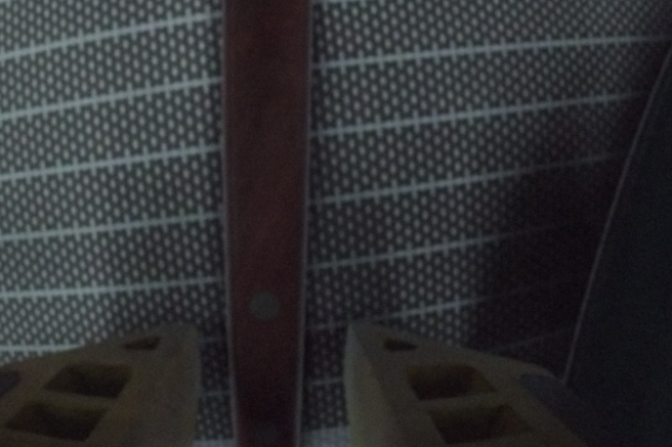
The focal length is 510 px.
If you want to line up with the spot at pixel (553,183), is it a left or a right move?
right
Along the line the hand is pointing, how far ahead of the fingertips does the spot at pixel (556,311) lie?
0.006 m
The spot at pixel (556,311): left or right of the hand?
right
How far forward is the spot at pixel (553,183), measured from the fingertips along where the gripper points?
0.016 m
As seen by the hand camera, should the hand move up or down to line up on the spot at pixel (553,183)?
up
